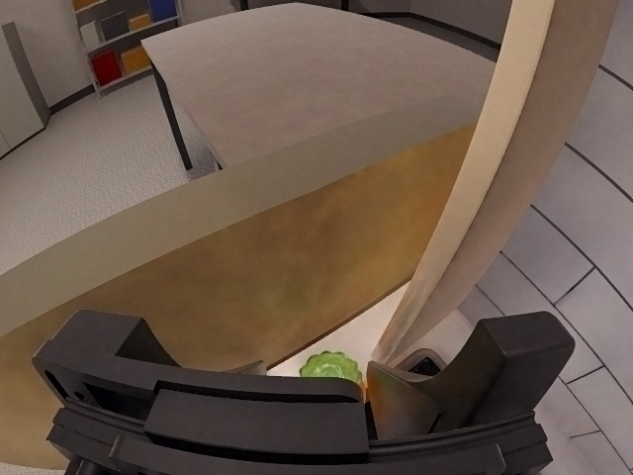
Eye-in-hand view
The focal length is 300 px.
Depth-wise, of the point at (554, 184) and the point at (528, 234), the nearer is the point at (554, 184).
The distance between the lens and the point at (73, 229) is 118 cm.
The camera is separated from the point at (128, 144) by 160 cm.
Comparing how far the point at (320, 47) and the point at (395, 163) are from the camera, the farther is the point at (320, 47).
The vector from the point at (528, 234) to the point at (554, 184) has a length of 3 cm.
